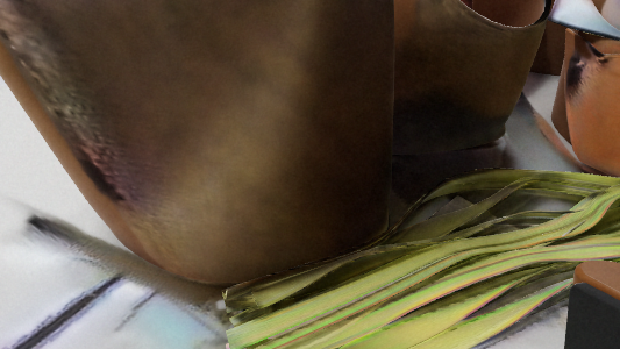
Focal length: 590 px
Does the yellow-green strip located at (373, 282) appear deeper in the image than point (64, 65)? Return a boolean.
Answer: True
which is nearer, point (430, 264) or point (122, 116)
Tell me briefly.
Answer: Should be point (122, 116).
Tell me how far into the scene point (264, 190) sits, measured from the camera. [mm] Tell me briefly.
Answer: 512 mm.
